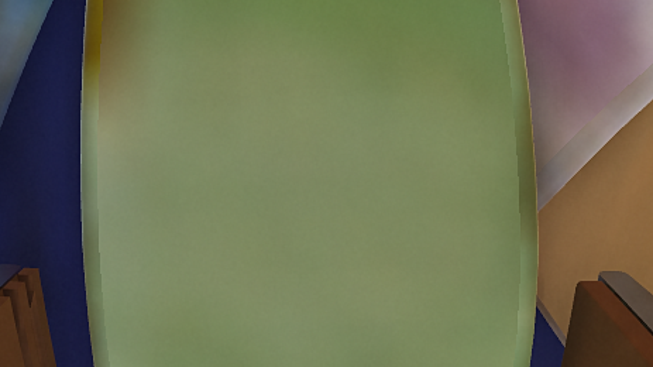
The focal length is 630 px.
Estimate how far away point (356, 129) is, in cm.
6.3
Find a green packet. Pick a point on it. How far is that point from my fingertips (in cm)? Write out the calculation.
Where the fingertips would meet: pixel (306, 333), depth: about 7.4 cm
Green packet: pixel (320, 120), depth: about 6.2 cm
Forward = object depth - fingertip depth = 6.2 - 7.4 = -1.2 cm
Right of the fingertips: about 0.2 cm
Down from the fingertips: about -2.3 cm
Straight-line distance = sqrt(forward^2 + right^2 + down^2) = sqrt((-1.2)^2 + 0.2^2 + (-2.3)^2) = 2.6 cm
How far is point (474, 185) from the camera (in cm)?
6.4
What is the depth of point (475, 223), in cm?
6.5
